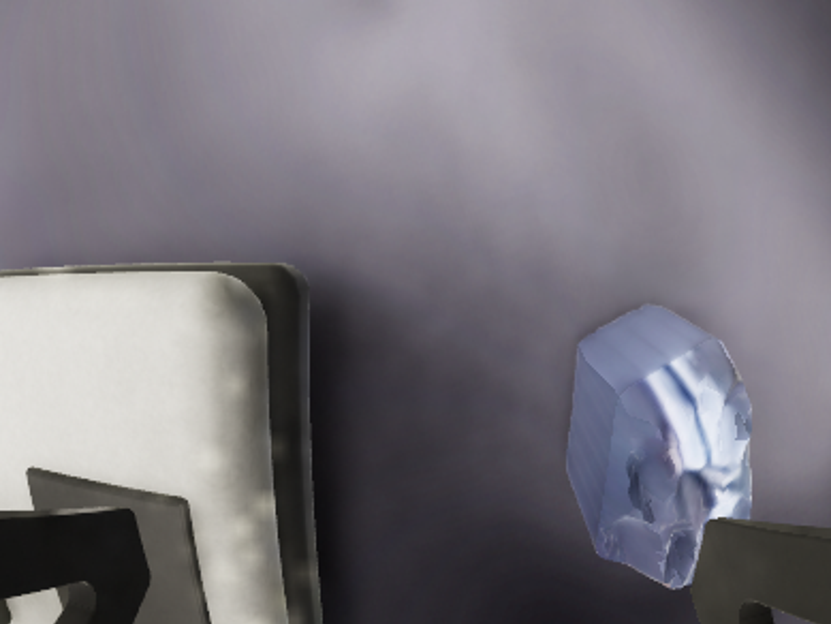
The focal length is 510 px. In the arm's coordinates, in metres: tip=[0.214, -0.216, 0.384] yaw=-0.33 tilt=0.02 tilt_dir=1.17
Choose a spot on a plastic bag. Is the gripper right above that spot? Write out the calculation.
Plastic bag: at (639, 426)
Going straight down, the gripper lands at: (447, 322)
Error right in the image: about 0.129 m
Error up in the image: about -0.054 m
Image right, in the arm's axes = (cos(yaw), sin(yaw)) = (cos(-0.33), sin(-0.33)) = (0.946, -0.324)
Image up, in the arm's axes = (-sin(yaw), cos(yaw)) = (0.324, 0.946)
Move = error right * image right + error up * image up = 0.129 * (0.946, -0.324) + (-0.054) * (0.324, 0.946) = (0.105, -0.093) m
Target = tip + move = (0.214, -0.216) + (0.105, -0.093) = (0.319, -0.309) m
Distance to move = sqrt(0.105^2 + (-0.093)^2) = 0.140 m
Lined up (within 0.02 m)? 0.140 >= 0.02, so no
